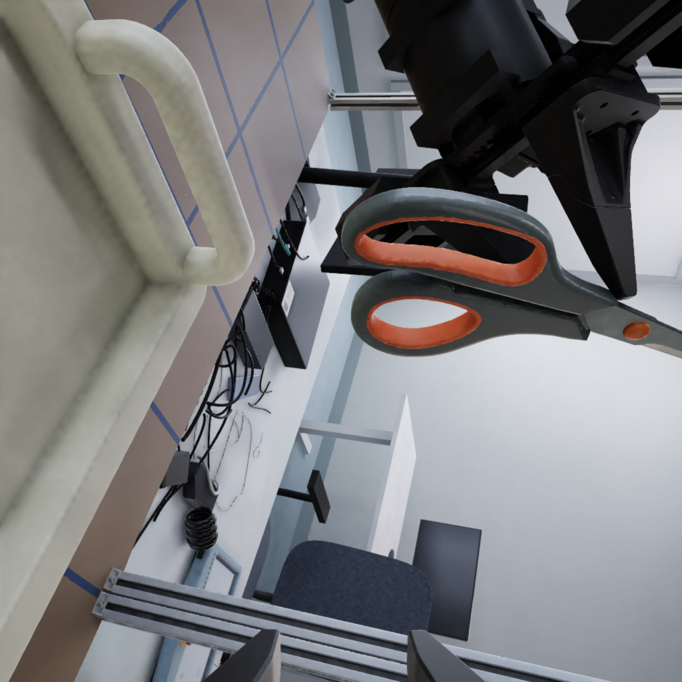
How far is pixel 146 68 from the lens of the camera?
270 mm

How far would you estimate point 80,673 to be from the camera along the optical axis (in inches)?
37.75

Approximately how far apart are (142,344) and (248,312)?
951 mm

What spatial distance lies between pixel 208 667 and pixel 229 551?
23.1cm

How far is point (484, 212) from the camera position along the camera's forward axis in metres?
0.213

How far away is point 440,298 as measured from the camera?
24.2cm

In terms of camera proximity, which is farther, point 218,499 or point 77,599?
point 218,499

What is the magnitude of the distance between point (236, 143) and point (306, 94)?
36.9 centimetres

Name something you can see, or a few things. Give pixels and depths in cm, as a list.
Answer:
- black coil (208, 534): 120.2 cm
- black cables (214, 415): 110.9 cm

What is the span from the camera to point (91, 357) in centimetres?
34.1

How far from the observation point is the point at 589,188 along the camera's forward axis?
0.232m

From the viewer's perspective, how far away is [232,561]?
1382 mm

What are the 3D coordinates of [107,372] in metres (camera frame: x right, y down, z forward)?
(-0.125, 0.017, 0.343)

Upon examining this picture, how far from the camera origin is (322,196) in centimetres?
180.7

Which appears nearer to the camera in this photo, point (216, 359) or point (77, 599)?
point (77, 599)

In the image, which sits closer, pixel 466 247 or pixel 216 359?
pixel 466 247

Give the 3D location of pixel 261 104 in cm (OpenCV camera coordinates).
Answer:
(-14.7, -43.5, 118.1)

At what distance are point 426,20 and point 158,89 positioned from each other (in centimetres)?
11.8
